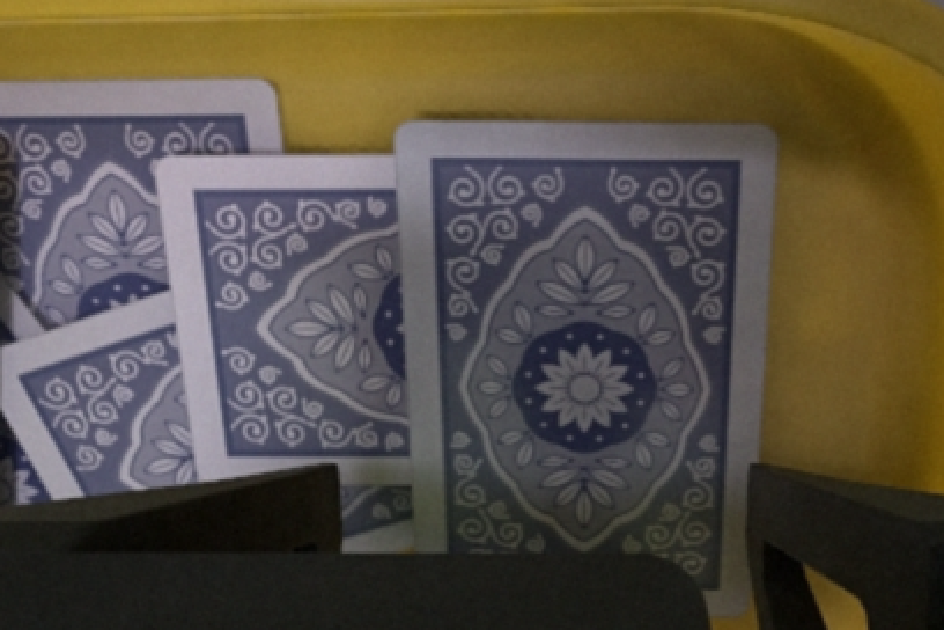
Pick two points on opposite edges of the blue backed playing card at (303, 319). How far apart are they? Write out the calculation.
True size ≈ 3.6 cm
Opposite edges: (176, 326), (402, 314)
Size in pixels = sqrt((402 - 176)^2 + (326 - 314)^2) = 226 px
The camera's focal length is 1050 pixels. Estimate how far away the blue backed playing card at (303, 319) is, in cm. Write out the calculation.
Distance = focal length * true size / size in pixels = 1050 * 3.6 / 226 = 16.7 cm
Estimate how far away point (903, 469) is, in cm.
17.0
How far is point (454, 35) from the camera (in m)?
0.154
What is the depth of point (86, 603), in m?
0.080
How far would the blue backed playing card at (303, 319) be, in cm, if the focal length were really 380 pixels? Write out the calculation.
Distance = focal length * true size / size in pixels = 380 * 3.6 / 226 = 6.1 cm
